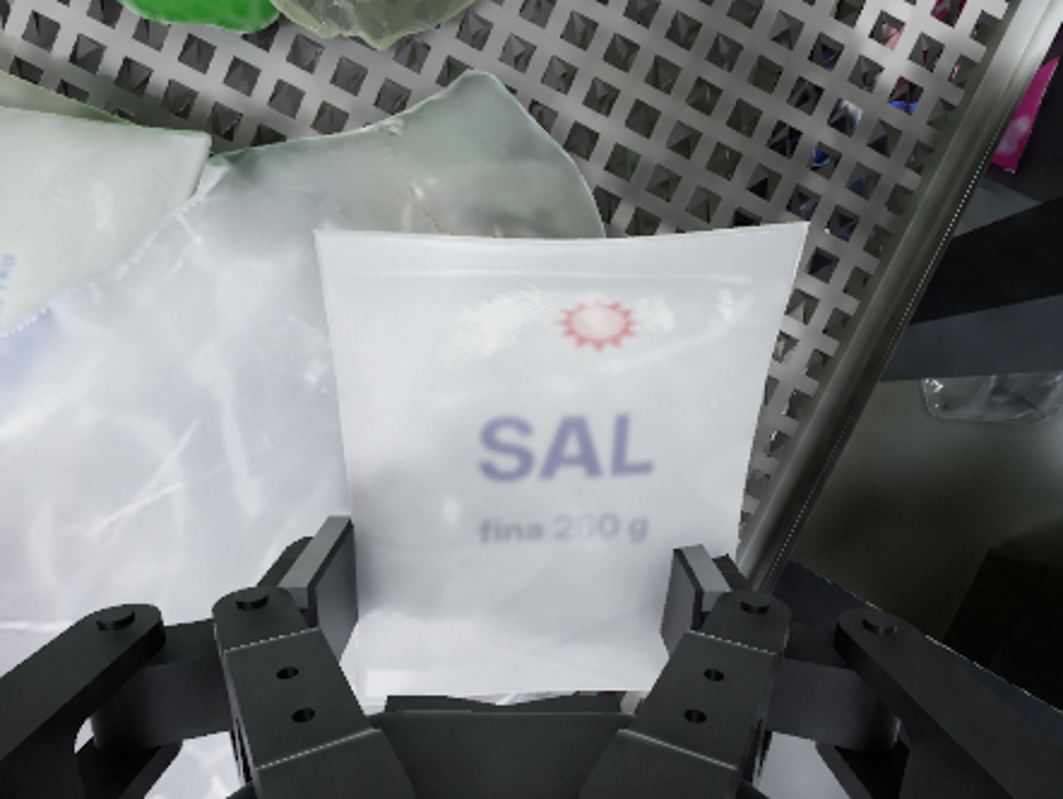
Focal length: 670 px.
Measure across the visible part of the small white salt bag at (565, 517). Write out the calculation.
Real size ≈ 10.1 cm
Opposite edges: (561, 241), (568, 690)
Size in the image = √((568 - 561)² + (690 - 241)²) = 449 px
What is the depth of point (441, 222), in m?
0.273
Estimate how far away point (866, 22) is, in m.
0.321
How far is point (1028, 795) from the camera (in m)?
0.073
